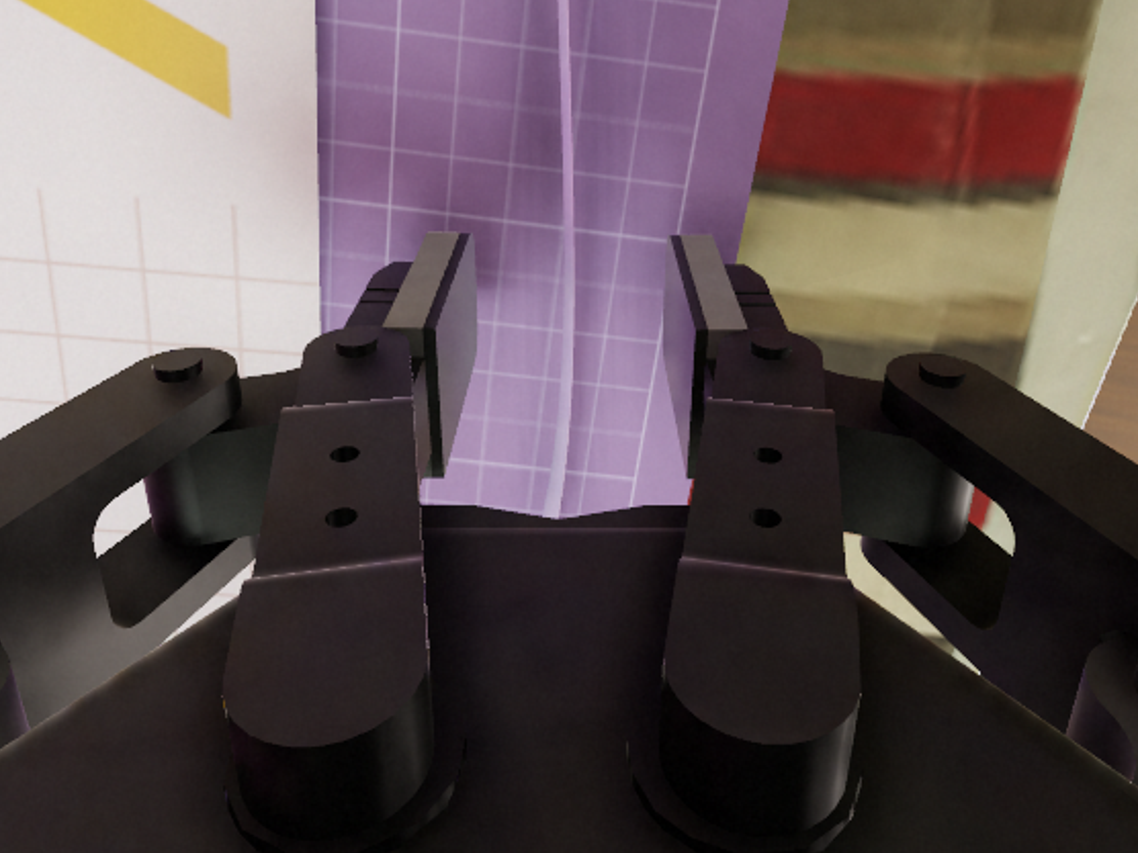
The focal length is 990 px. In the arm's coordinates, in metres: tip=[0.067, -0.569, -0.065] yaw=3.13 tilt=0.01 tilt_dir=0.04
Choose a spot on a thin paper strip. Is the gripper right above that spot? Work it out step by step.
Thin paper strip: at (570, 248)
Going straight down, the gripper lands at: (571, 282)
Gap right in the image ≈ 0.000 m
Gap up in the image ≈ 0.006 m
Image right, in the arm's axes = (cos(yaw), sin(yaw)) = (cos(3.13), sin(3.13)) = (-1.000, 0.012)
Image up, in the arm's axes = (-sin(yaw), cos(yaw)) = (-0.012, -1.000)
Move = gap right * image right + gap up * image up = 0.000 * (-1.000, 0.012) + 0.006 * (-0.012, -1.000) = (0.000, -0.006) m
Goal = tip + move = (0.067, -0.569) + (0.000, -0.006) = (0.067, -0.575) m
Distance to move = sqrt(0.000^2 + (-0.006)^2) = 0.006 m
Lined up (within 0.02 m)? 0.006 < 0.02, so yes
